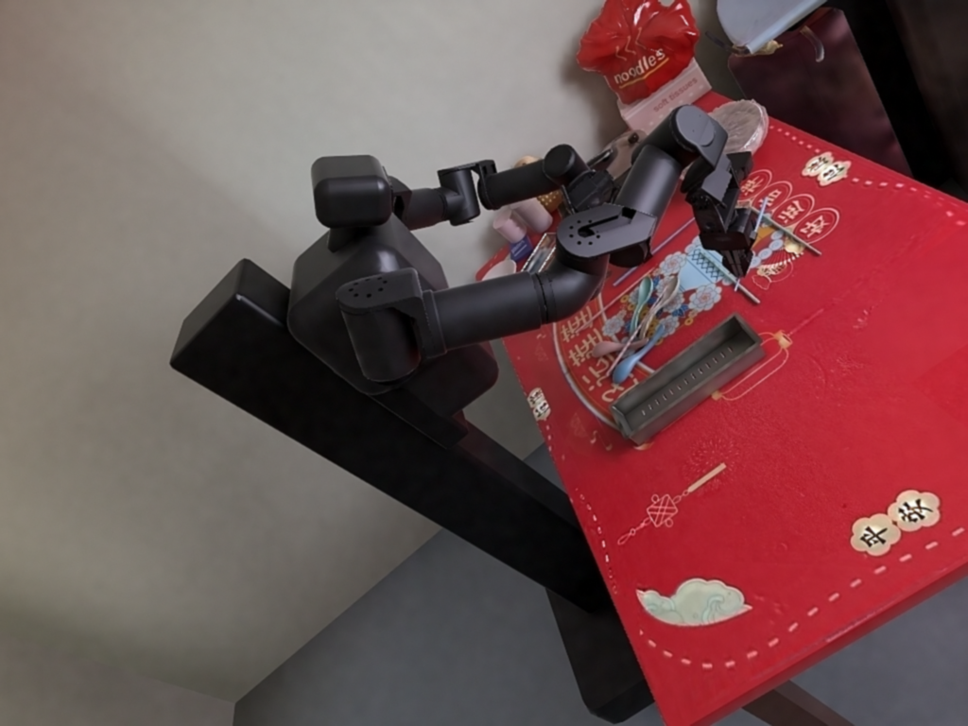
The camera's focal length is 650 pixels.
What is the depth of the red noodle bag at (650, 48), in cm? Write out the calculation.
Actual span: about 25.6 cm
Endpoints: (602, 7), (679, 74)
Apparent span = sqrt((679 - 602)^2 + (74 - 7)^2) = 102 px
Distance = focal length * actual span / apparent span = 650 * 25.6 / 102 = 163.1 cm
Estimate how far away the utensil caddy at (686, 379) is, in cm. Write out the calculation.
Actual span: about 28.9 cm
Endpoints: (620, 429), (754, 330)
Apparent span = sqrt((754 - 620)^2 + (429 - 330)^2) = 167 px
Distance = focal length * actual span / apparent span = 650 * 28.9 / 167 = 112.5 cm
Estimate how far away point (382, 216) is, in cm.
96.1
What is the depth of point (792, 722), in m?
1.10
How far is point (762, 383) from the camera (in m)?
1.08
